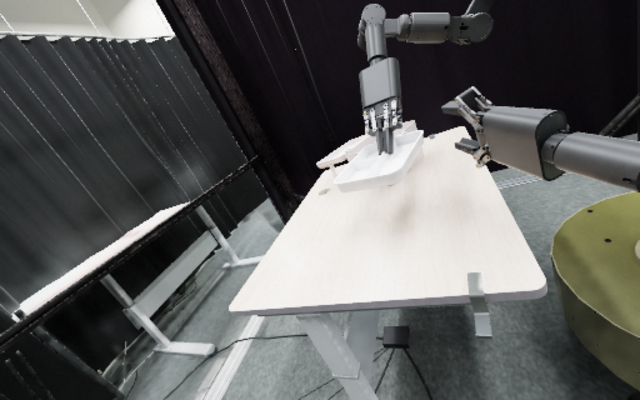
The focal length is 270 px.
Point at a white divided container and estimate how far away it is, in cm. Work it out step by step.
Pixel: (383, 165)
Edge pixels: (336, 177), (417, 153)
Apparent span = √((417 − 336)² + (177 − 153)²) = 84 px
Physical span ≈ 17.8 cm
Distance from the camera = focal length × physical span / apparent span = 270 × 17.8 / 84 = 57.2 cm
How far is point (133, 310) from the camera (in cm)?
148.4
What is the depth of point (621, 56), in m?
1.438
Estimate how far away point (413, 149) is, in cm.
55.1
